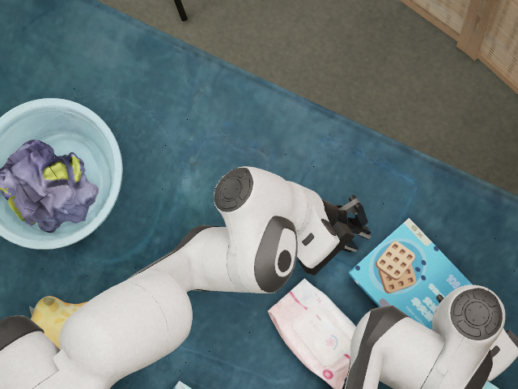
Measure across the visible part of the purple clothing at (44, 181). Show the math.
True span ≈ 16.4 cm
Edge pixels: (17, 150), (79, 222)
Span in pixels = √((79 - 17)² + (222 - 150)²) = 95 px
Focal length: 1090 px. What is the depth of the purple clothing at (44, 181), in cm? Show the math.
Distance = focal length · true span / span in pixels = 1090 · 16.4 / 95 = 188.2 cm
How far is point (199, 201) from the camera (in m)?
1.895
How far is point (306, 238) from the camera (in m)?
1.637
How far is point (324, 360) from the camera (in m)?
1.793
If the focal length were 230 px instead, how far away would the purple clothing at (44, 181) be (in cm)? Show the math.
Distance = focal length · true span / span in pixels = 230 · 16.4 / 95 = 39.7 cm
